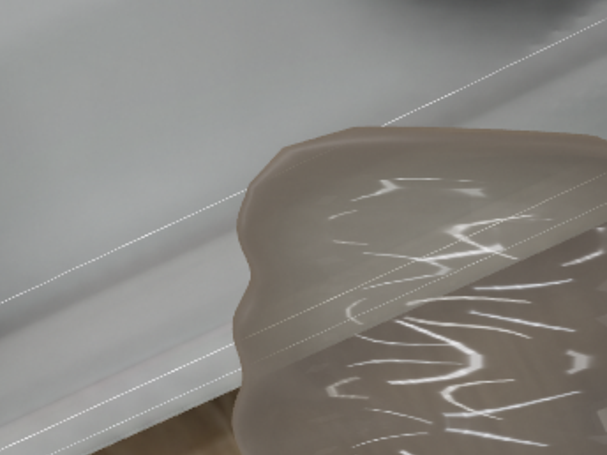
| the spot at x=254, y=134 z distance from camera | 31 cm |
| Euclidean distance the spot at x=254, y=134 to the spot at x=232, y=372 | 10 cm |
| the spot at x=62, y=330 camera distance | 28 cm |
